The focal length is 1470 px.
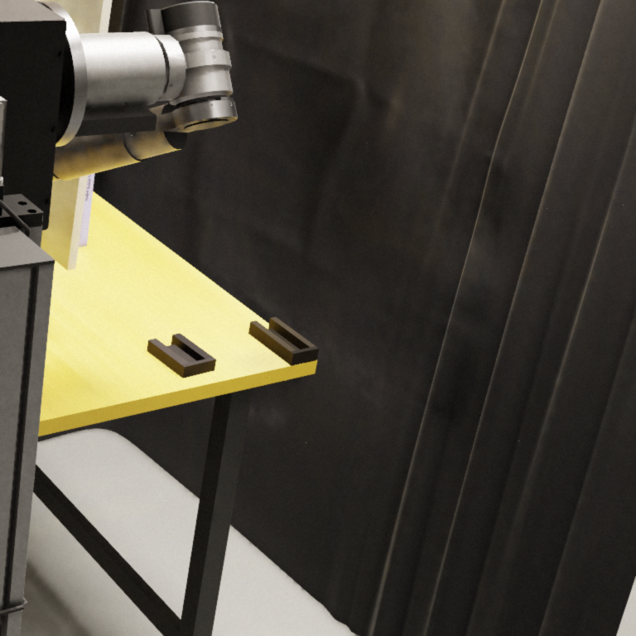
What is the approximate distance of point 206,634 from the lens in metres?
2.50

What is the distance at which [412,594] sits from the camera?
274.8 centimetres

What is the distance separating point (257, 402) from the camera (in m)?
3.02

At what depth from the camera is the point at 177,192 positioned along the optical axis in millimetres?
3085

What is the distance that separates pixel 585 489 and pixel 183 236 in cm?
111.5

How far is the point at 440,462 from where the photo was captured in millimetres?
2640

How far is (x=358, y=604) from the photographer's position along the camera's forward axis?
9.418 ft

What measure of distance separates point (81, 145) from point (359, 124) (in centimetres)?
111.2

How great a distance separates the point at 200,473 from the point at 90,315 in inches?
38.97

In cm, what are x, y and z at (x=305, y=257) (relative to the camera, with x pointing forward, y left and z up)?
(286.9, 2.3, 11.8)

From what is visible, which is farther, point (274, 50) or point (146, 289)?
point (274, 50)

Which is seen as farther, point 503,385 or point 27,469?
point 503,385

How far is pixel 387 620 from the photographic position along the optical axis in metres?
2.80

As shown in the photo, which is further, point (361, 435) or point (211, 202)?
point (211, 202)

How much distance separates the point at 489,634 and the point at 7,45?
154.3 centimetres

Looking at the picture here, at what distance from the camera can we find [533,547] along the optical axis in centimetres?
247.5

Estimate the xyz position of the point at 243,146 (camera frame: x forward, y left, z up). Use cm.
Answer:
(292.9, 15.0, 34.2)
